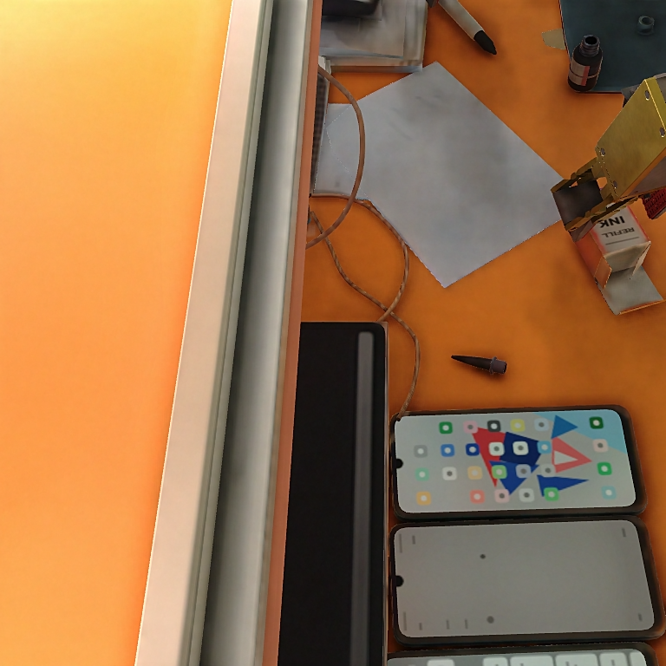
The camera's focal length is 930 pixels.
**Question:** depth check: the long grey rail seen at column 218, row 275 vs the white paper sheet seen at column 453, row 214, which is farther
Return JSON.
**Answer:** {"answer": "white paper sheet"}

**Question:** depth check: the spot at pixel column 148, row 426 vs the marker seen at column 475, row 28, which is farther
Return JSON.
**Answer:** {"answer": "marker seen at column 475, row 28"}

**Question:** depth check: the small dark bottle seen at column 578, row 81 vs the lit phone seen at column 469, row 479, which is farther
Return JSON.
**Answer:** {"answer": "small dark bottle"}

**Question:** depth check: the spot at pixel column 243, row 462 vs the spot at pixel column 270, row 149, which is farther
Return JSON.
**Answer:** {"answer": "spot at pixel column 270, row 149"}

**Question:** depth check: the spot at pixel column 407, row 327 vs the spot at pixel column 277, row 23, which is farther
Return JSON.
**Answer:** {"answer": "spot at pixel column 407, row 327"}

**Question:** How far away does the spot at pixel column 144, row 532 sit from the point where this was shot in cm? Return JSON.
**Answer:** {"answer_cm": 32.0}

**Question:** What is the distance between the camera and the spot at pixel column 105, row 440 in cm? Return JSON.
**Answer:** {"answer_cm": 34.0}

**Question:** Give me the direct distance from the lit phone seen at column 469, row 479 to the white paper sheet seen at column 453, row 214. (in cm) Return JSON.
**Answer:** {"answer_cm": 23.9}

